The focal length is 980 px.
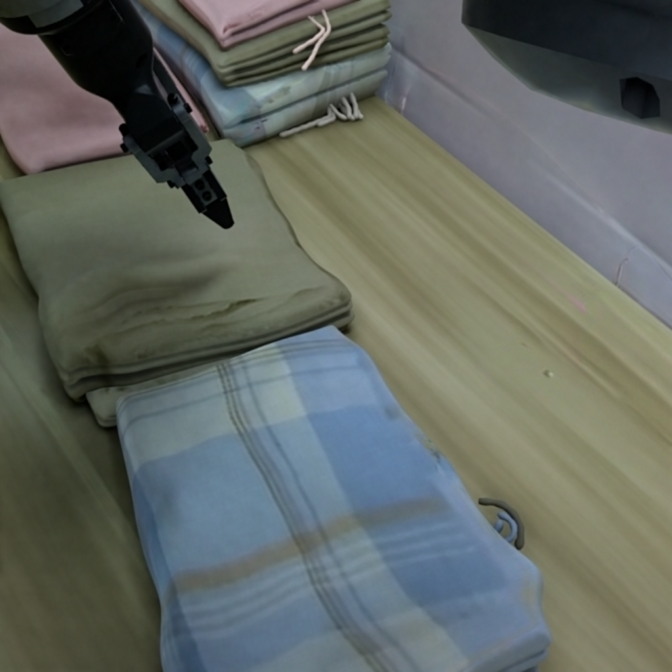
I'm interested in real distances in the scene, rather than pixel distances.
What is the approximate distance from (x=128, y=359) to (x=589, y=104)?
1.636 ft

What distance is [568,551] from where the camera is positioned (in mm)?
586

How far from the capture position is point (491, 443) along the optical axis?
0.64 m

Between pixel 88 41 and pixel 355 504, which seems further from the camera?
pixel 355 504

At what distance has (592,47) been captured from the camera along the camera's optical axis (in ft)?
0.46

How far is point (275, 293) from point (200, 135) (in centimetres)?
16.0

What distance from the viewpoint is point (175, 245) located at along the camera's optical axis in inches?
27.43

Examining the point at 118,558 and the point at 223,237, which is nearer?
the point at 118,558

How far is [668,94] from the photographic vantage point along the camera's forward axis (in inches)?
5.42

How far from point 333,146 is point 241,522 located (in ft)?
1.45

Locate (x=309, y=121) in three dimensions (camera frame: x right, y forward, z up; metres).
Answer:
(-0.024, 0.888, 0.195)

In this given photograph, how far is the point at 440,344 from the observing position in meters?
0.70

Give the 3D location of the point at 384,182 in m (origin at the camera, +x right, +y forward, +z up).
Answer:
(0.041, 0.832, 0.131)

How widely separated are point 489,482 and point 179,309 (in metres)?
0.23

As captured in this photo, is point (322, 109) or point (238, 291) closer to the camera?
point (238, 291)

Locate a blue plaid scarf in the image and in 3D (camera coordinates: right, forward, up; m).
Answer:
(254, 576), at (-0.041, 0.492, -0.121)

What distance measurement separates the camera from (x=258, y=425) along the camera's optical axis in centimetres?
56.3

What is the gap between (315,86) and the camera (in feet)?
2.81
